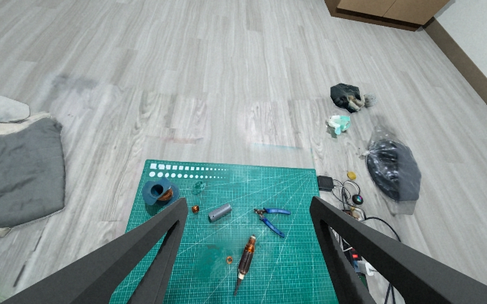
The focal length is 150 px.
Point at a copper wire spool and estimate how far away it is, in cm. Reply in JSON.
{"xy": [173, 190], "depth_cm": 46.8}
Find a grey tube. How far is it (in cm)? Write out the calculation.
Position in the image: (217, 211)
Opposite edges: (210, 217), (230, 206)
Apparent span = sqrt((230 - 210)**2 + (217 - 206)**2) = 23 px
True span ~ 6.5 cm
Distance = focal length * true span / apparent span = 150 * 6.5 / 23 = 42.4 cm
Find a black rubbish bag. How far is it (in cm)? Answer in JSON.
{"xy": [342, 89], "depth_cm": 114.1}
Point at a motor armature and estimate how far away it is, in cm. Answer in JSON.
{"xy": [243, 265], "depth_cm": 39.8}
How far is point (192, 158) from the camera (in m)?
0.784
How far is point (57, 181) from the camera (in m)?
0.634
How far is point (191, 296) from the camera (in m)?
0.381
